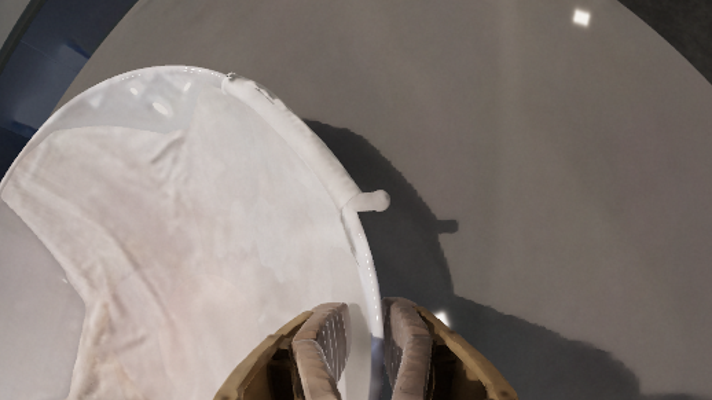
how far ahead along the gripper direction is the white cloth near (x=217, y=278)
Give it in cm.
8.0cm
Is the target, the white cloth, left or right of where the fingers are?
left
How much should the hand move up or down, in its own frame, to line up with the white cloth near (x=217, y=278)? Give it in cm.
1.6cm down
